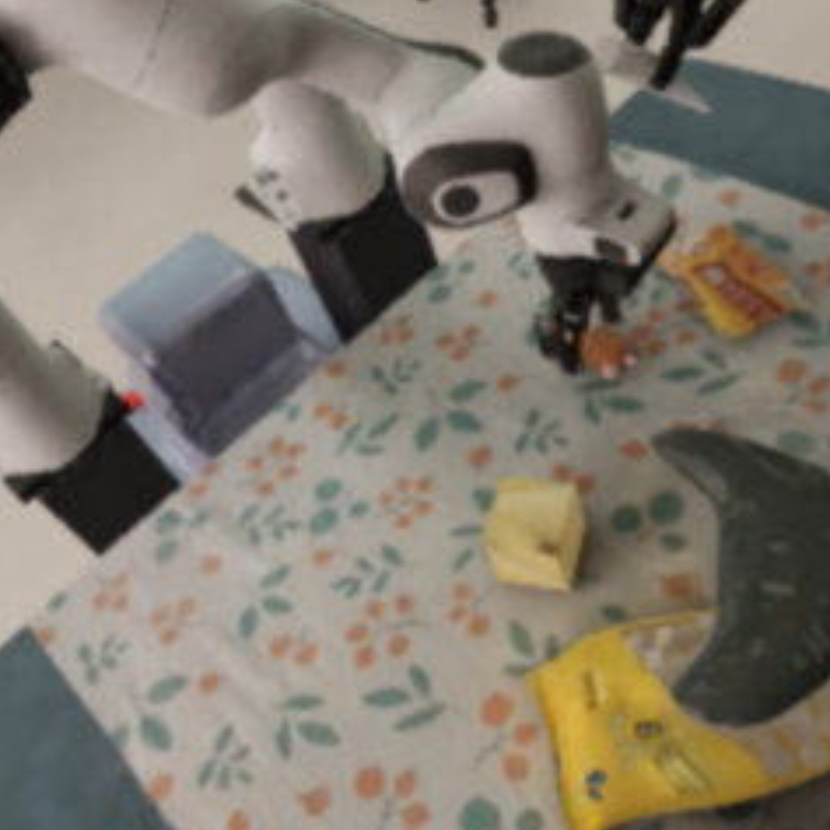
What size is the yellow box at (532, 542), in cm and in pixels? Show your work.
Physical size ≈ 9.4 cm
Endpoints: (525, 584), (543, 480)
Size in the image = √((543 - 525)² + (584 - 480)²) = 106 px
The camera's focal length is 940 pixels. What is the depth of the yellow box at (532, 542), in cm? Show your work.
Depth = focal length × physical size / size in the image = 940 × 9.4 / 106 = 83.4 cm
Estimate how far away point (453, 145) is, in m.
0.732
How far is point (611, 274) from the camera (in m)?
0.794
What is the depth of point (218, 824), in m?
0.797
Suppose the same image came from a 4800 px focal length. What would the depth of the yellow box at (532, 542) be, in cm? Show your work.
Depth = focal length × physical size / size in the image = 4800 × 9.4 / 106 = 425.7 cm
